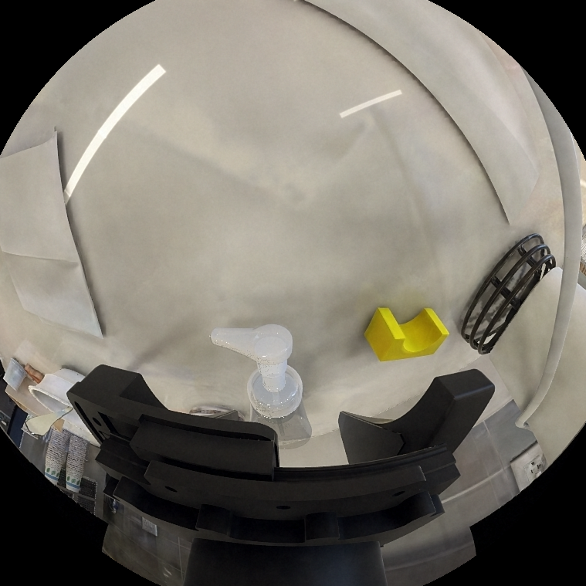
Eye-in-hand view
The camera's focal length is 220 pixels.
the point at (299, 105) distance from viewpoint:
0.075 m
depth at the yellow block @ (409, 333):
0.170 m
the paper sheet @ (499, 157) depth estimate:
0.086 m
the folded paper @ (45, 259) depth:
0.087 m
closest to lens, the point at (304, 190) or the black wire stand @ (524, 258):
the point at (304, 190)
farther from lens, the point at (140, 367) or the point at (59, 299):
the point at (140, 367)
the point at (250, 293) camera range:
0.138 m
